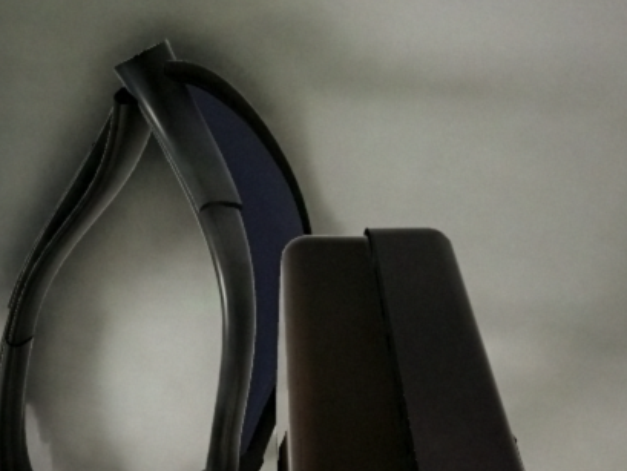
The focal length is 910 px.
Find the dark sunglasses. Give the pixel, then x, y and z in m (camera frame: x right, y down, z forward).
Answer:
(258, 207), at (-0.009, -0.005, 0.153)

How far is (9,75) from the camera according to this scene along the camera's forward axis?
0.515 ft

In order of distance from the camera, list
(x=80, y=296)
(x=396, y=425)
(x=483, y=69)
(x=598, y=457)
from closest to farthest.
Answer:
(x=396, y=425) → (x=483, y=69) → (x=80, y=296) → (x=598, y=457)

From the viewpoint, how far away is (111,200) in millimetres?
166

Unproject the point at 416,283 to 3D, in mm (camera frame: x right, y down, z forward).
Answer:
(7, 3, 65)

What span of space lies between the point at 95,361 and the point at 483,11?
10.6 centimetres

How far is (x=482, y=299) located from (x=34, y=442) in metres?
0.106

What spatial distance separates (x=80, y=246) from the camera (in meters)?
0.178

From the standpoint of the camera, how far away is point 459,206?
0.177 meters

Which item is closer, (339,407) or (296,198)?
(339,407)

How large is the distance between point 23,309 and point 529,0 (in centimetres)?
10.9

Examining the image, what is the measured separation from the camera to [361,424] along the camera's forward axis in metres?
0.055

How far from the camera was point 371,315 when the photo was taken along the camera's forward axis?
6.3 cm

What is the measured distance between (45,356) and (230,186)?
2.94 inches

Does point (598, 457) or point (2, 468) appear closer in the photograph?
point (2, 468)

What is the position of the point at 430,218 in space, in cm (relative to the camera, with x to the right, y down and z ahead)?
(2.2, -0.3, 17.8)

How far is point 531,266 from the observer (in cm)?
18.6

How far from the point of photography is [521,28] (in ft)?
0.518
